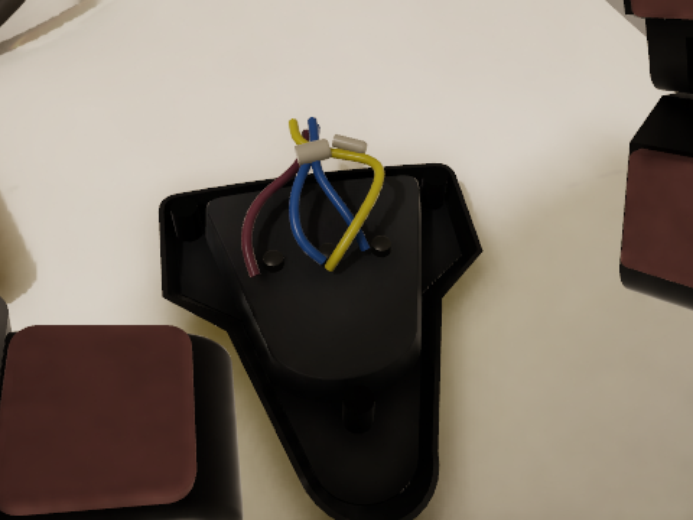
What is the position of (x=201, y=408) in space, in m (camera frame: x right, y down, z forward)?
(-0.018, 0.018, 0.089)

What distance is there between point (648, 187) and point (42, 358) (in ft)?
0.273

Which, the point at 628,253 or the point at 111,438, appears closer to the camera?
the point at 111,438

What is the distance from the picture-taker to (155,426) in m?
0.082

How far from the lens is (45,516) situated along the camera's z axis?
3.01 inches

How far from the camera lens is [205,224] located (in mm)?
240

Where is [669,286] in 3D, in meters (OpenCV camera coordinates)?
(0.049, 0.004, 0.107)

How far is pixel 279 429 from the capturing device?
19.1 cm

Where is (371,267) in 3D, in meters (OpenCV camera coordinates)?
(0.008, 0.002, 0.215)

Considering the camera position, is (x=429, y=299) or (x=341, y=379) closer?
(x=341, y=379)

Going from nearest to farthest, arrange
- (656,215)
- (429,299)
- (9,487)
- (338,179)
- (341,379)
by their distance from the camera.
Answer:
(9,487)
(656,215)
(341,379)
(429,299)
(338,179)

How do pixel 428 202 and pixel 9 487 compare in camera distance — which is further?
pixel 428 202

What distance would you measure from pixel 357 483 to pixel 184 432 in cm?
11.3

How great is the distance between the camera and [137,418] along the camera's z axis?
8.2 cm

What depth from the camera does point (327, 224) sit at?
0.732ft

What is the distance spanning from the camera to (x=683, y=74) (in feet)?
0.331

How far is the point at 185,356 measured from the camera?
8.9cm

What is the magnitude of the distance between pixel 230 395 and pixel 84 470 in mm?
22

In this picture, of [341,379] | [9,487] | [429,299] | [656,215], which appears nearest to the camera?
[9,487]

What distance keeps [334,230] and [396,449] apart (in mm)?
69

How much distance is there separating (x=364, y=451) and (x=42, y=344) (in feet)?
0.400

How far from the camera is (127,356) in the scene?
87mm

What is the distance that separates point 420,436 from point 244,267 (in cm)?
7.1
